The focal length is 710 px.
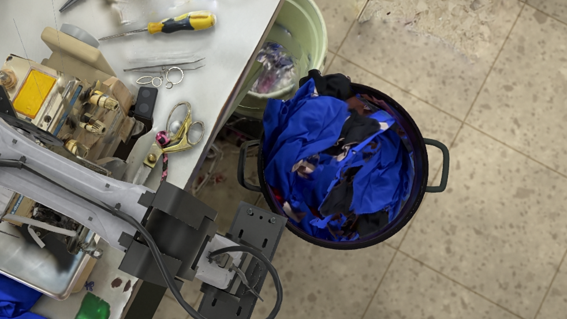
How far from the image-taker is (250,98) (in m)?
1.687

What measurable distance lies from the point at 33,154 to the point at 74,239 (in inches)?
8.98

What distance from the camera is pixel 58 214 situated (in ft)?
3.279

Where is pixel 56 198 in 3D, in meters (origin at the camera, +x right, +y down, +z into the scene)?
(-0.206, 0.036, 0.646)

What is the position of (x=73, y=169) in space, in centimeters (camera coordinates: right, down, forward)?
(-19.2, 0.9, 65.1)

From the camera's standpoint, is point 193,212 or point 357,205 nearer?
point 193,212

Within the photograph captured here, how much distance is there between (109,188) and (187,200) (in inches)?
2.86

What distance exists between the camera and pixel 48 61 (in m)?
1.045

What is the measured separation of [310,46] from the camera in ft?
5.922

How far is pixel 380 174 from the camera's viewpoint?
4.951 feet

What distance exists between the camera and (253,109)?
165.4 centimetres

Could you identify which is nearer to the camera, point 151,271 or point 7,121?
point 151,271

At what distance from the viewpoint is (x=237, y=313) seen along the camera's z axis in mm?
1095

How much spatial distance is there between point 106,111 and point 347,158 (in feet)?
2.086

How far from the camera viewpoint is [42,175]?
0.638m

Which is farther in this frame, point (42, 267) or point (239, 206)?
point (239, 206)

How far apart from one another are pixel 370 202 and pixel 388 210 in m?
0.043

